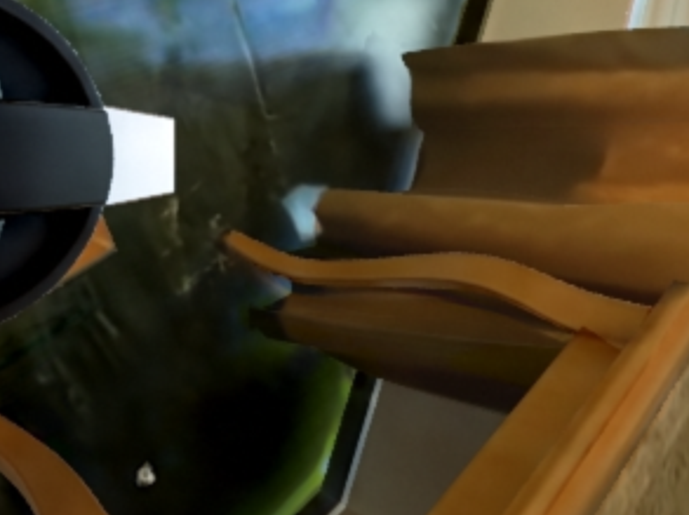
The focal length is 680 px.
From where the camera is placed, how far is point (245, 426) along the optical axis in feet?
3.777

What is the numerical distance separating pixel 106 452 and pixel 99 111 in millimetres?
879

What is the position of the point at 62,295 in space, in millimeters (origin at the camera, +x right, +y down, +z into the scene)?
(-384, 51, 886)

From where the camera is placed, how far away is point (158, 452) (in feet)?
3.388

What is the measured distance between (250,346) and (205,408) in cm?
12.0

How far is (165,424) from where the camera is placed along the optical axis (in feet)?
3.397

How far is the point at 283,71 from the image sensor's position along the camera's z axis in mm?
1123

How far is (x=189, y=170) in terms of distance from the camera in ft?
3.309

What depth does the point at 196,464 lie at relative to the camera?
1086 mm

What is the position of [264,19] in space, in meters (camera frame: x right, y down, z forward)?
(-0.137, -0.398, 1.080)

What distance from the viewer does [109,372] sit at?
954 mm

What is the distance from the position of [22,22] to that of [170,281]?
859mm

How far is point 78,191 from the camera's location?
0.188 m

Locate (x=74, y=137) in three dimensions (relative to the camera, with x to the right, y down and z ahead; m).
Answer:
(-0.078, -0.034, 0.183)

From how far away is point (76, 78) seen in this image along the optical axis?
0.188 meters

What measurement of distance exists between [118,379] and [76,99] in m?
0.842
